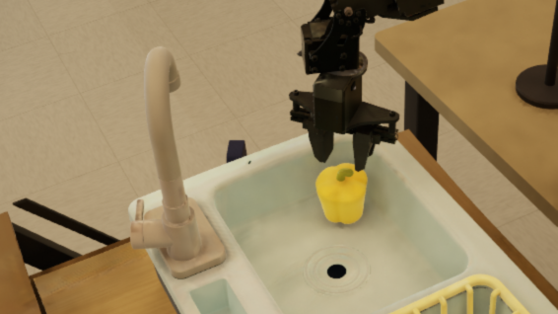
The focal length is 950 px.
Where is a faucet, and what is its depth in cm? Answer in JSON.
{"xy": [187, 230], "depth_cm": 79.1}
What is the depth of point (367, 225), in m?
0.916
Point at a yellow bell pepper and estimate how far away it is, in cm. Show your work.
Pixel: (348, 185)
Edge pixels: (335, 222), (344, 162)
Span in pixels = sqrt((344 - 335)^2 + (222 - 162)^2) = 61 px
Actual span: about 5.7 cm
Depth = focal length * actual span / span in pixels = 950 * 5.7 / 61 = 88.8 cm
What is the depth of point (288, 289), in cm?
86.7
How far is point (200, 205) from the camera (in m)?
0.875
